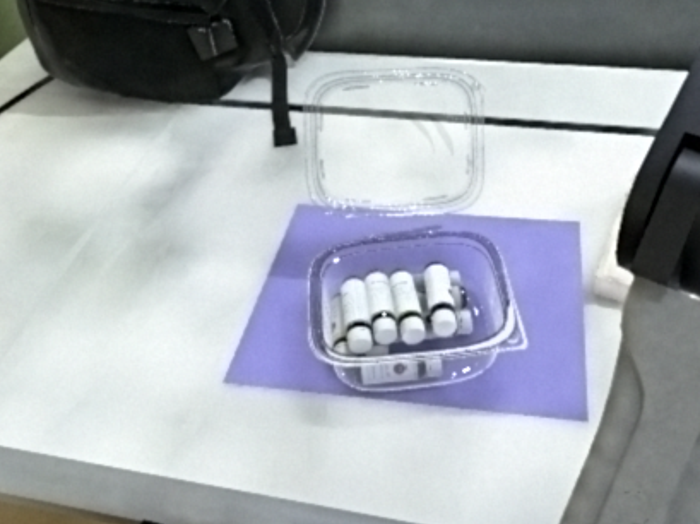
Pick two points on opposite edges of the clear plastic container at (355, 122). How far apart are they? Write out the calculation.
Actual size ≈ 18.0 cm
Edges: (305, 142), (483, 142)
Size in pixels = 483 − 305 = 178 px
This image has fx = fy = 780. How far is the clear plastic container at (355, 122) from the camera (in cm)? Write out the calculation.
Depth = focal length × actual size ÷ size in pixels = 780 × 18.0 ÷ 178 = 78.9 cm
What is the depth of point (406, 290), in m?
0.73
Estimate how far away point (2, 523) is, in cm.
140.3
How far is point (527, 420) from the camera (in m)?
0.67
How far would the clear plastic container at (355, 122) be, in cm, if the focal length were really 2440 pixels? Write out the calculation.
Depth = focal length × actual size ÷ size in pixels = 2440 × 18.0 ÷ 178 = 246.7 cm
